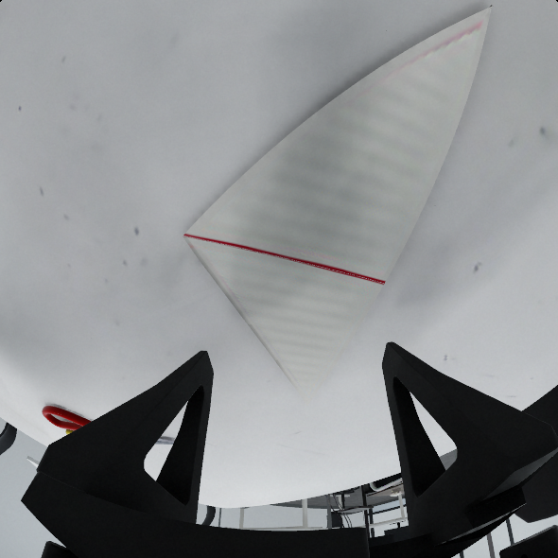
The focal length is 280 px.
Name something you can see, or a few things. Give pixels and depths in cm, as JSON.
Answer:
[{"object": "scissors", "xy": [47, 409], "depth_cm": 22.3}, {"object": "white lined paper", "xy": [323, 193], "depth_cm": 9.4}]

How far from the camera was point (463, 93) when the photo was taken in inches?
2.63

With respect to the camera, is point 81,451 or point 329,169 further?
point 329,169

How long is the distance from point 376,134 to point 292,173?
0.03 meters

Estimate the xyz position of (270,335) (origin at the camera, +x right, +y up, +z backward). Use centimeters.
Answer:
(-0.5, -2.8, -13.7)

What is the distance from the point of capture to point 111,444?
4.6 cm

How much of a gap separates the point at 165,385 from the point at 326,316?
0.08 m

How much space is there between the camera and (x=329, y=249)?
0.11 meters

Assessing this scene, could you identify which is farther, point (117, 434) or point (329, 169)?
point (329, 169)

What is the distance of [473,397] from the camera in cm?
5.5

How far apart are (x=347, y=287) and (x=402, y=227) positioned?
3.6cm

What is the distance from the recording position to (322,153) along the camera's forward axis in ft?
0.28

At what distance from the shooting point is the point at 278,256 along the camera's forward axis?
11.1 centimetres

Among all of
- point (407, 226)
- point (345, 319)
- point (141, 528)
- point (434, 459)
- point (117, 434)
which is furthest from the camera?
point (345, 319)

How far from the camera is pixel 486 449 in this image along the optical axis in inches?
1.52

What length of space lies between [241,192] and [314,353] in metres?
0.09

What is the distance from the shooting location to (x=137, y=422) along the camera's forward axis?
2.21 inches

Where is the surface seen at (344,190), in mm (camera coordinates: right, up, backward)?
(24, 32, -94)
